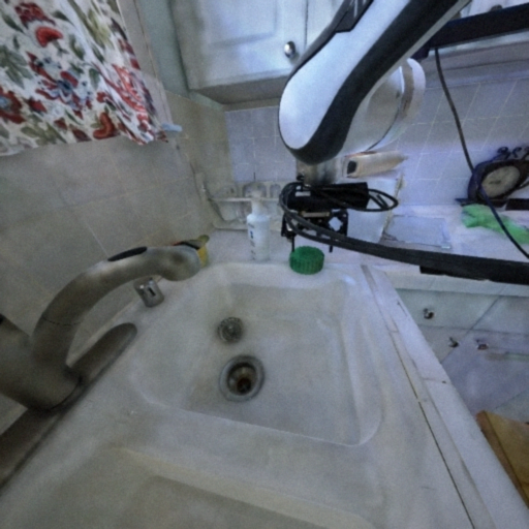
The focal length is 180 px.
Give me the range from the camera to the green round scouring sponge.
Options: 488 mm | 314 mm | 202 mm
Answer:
488 mm
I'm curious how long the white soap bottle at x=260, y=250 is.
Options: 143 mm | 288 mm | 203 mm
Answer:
143 mm
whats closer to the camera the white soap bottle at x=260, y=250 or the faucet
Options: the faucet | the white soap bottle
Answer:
the faucet
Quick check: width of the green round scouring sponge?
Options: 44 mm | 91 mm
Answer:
91 mm
